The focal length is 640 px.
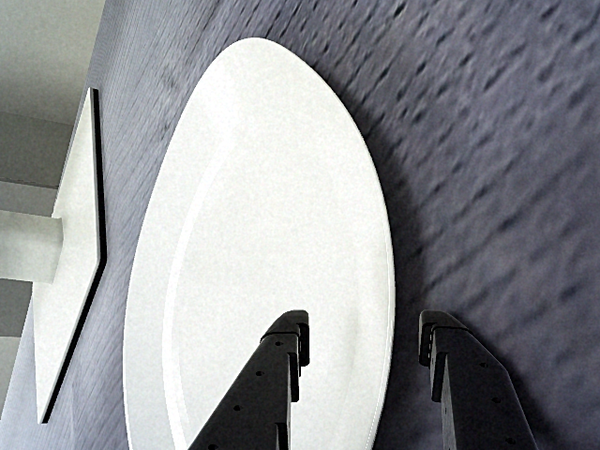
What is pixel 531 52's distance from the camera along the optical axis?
14.0 cm

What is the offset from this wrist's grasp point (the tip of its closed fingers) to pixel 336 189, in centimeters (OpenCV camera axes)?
(-0.5, -3.2, 3.8)

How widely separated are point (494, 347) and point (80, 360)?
0.422 m

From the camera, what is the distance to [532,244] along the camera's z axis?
0.133 metres

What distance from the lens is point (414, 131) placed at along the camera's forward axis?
171mm

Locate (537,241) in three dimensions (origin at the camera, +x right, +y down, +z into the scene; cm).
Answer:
(4.9, 0.3, 13.2)

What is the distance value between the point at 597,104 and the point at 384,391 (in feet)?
0.238

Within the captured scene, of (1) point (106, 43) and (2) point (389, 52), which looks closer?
(2) point (389, 52)

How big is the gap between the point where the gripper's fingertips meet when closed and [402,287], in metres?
0.021

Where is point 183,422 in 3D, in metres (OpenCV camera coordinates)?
(-0.050, 0.085, 0.275)

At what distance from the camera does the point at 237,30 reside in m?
0.294

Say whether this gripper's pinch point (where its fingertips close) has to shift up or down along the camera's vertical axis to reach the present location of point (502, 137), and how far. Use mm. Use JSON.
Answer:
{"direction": "up", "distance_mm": 42}

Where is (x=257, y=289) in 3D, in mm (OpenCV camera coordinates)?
(-15, 23, 232)

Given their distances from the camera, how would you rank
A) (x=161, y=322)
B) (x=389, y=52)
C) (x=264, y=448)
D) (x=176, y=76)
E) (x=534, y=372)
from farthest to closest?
(x=176, y=76), (x=161, y=322), (x=389, y=52), (x=534, y=372), (x=264, y=448)

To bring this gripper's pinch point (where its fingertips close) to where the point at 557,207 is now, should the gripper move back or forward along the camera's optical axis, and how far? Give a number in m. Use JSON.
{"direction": "back", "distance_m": 0.022}

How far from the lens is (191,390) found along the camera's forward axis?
274 millimetres

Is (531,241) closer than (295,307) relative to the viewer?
Yes

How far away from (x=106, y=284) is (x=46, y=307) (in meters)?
0.202

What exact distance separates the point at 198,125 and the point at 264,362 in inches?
6.83

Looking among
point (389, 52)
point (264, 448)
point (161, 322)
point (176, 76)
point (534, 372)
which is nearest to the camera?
point (264, 448)

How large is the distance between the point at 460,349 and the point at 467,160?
46 millimetres

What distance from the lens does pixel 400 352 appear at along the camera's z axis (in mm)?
165

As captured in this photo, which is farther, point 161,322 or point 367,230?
point 161,322

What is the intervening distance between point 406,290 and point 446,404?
0.044m

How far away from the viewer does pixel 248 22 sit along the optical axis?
0.930 ft

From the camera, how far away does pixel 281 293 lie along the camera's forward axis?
215mm

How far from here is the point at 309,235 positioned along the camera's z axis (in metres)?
0.204
